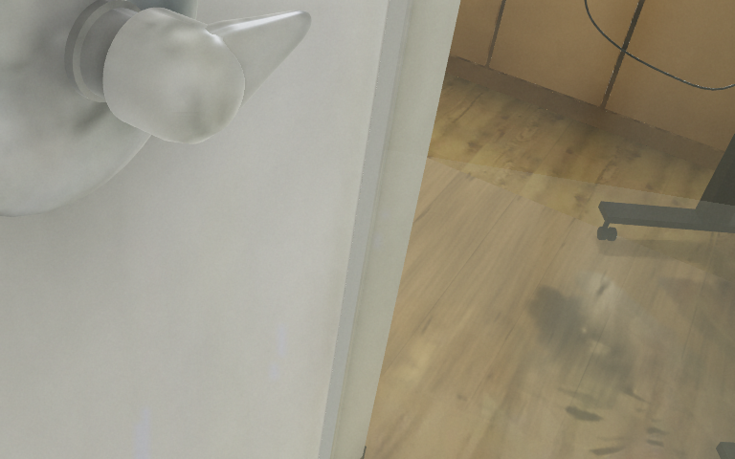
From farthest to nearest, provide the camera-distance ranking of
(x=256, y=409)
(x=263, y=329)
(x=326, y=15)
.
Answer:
1. (x=256, y=409)
2. (x=263, y=329)
3. (x=326, y=15)

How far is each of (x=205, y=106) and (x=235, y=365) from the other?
396mm

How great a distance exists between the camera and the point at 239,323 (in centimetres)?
62.7

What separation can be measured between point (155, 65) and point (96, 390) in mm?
264

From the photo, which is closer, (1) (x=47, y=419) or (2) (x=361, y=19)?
(1) (x=47, y=419)

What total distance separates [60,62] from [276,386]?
0.51 metres

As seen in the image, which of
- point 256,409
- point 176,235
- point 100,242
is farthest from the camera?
point 256,409

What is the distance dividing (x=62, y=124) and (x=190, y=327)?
256 millimetres

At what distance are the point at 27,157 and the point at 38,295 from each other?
10.1cm

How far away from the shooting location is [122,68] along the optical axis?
0.972ft

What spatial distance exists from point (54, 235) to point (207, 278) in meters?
0.17

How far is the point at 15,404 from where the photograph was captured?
16.18 inches

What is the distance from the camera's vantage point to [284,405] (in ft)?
2.68

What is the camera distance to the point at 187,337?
21.83 inches

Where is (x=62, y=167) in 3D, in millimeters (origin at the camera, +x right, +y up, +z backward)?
(-139, 28, -342)

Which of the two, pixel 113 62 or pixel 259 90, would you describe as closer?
pixel 113 62

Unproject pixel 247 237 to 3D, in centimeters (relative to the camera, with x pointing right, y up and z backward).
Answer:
(-9.2, -0.6, -57.6)

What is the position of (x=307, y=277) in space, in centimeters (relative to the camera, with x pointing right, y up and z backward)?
(-5.8, -4.7, -72.2)

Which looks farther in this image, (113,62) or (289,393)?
(289,393)

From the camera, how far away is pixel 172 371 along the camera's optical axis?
0.56 m

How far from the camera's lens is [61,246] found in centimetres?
39.2

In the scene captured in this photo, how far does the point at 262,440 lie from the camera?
79.7 cm

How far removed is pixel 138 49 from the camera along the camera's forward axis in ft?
0.97
